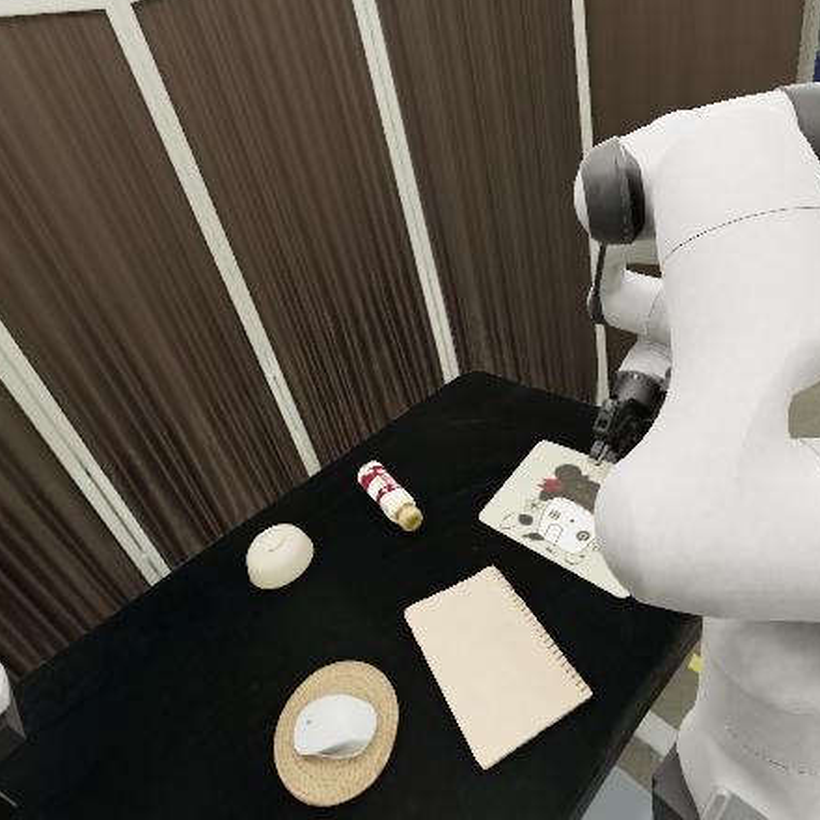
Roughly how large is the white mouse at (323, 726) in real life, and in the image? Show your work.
Actual size ≈ 10.1 cm
Edges: (294, 726), (376, 726)
Apparent size = 376 - 294 = 82 px
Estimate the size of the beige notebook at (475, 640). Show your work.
Actual size ≈ 21.0 cm
Edges: (442, 591), (538, 732)
Apparent size = √((538 - 442)² + (732 - 591)²) = 171 px
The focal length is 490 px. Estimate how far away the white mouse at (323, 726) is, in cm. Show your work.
Depth = focal length · actual size / apparent size = 490 · 10.1 / 82 = 60.4 cm
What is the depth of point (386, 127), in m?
1.196
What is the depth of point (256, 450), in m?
1.553
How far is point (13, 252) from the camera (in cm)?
105.0
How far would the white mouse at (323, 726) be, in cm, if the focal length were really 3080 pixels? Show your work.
Depth = focal length · actual size / apparent size = 3080 · 10.1 / 82 = 379.4 cm
